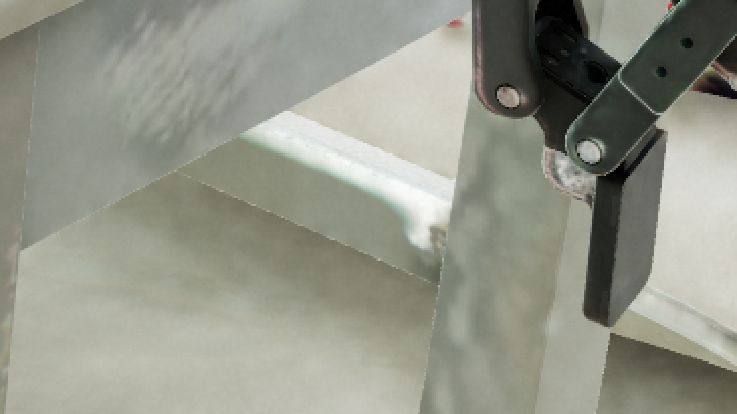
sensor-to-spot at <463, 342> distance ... 39.0 inches.
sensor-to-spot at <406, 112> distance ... 43.2 inches.
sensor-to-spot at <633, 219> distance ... 32.8 inches.
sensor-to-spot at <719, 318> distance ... 41.0 inches.
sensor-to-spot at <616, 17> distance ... 37.2 inches.
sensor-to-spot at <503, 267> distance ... 38.4 inches.
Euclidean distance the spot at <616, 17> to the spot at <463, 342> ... 3.7 inches.
